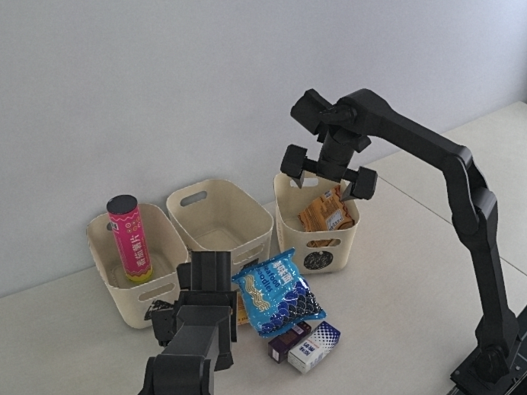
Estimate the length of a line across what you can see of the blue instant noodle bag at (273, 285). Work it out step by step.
Physical span ≈ 14.2 cm
Opposite edges: (263, 261), (292, 327)
Span in pixels = √((292 − 263)² + (327 − 261)²) = 72 px
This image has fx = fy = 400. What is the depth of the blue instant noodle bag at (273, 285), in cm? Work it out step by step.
Distance = focal length × physical span / span in pixels = 400 × 14.2 / 72 = 78.9 cm
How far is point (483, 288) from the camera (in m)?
0.560
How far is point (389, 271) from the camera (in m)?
0.916
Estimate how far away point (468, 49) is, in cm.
147.9
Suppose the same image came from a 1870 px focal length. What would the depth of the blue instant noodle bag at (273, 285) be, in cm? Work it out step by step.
Distance = focal length × physical span / span in pixels = 1870 × 14.2 / 72 = 368.8 cm
